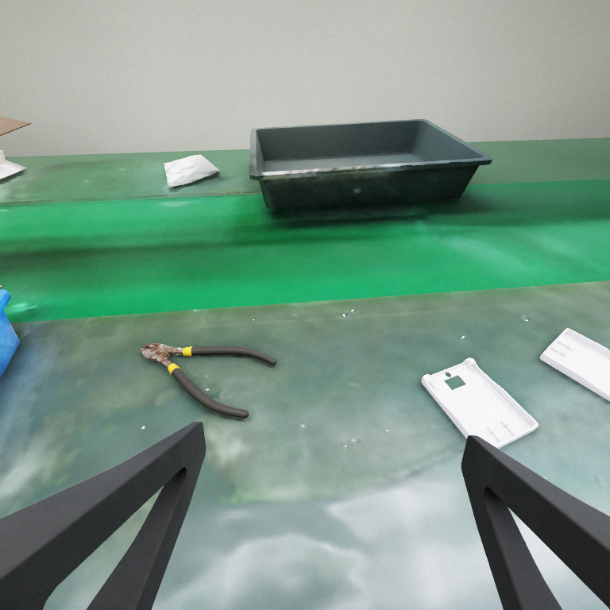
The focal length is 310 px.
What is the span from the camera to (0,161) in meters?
0.822

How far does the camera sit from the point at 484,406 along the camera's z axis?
12.44 inches

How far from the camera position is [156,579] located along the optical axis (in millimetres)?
85

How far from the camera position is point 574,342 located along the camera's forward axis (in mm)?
379

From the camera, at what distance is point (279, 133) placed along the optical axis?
2.761ft

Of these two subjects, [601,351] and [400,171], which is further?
[400,171]

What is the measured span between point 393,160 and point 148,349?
2.632ft

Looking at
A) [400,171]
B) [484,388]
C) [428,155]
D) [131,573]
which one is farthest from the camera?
[428,155]

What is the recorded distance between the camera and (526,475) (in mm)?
75

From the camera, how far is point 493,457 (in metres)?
0.085

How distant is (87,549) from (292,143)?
936 mm

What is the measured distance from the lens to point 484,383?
33.6 centimetres

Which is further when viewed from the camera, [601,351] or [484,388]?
[601,351]

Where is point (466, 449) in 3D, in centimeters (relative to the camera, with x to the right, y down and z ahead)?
(5.2, 4.7, 10.1)

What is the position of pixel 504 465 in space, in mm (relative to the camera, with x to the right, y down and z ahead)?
(51, 41, 80)

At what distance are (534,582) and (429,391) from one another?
0.865ft
